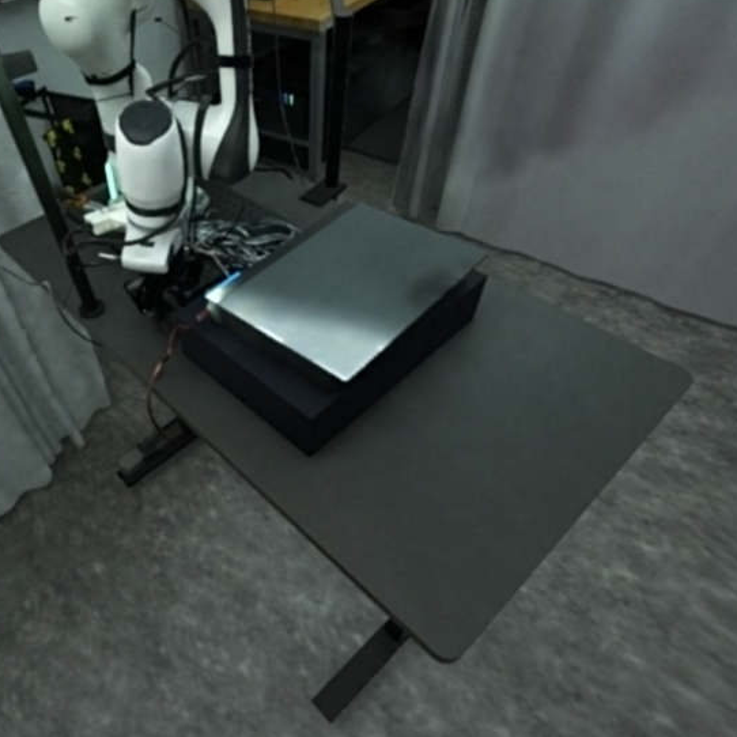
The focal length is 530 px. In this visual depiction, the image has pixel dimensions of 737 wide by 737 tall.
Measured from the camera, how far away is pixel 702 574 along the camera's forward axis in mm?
1824

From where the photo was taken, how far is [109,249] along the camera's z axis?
3.440 ft

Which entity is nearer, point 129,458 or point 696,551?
point 129,458

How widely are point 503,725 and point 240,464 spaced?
1174 mm

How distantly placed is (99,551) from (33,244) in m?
1.005

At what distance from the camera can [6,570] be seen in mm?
1429

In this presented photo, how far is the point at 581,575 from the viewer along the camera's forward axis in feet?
5.758

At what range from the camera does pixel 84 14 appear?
30.57 inches

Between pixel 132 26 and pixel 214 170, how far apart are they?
14.68 inches

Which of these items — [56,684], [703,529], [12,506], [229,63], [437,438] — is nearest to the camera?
[229,63]

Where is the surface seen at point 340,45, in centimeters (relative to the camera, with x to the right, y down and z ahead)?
(-7.6, -58.6, 105.1)

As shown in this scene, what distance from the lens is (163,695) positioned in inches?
51.01

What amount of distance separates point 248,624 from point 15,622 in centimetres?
70.8

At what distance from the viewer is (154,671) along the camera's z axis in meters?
1.331

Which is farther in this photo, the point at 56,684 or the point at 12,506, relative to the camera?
the point at 12,506

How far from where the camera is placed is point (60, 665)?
1.286 meters

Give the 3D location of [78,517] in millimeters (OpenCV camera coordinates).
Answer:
(-995, 507, 1592)

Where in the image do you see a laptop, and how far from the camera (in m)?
(362,267), 0.838 m
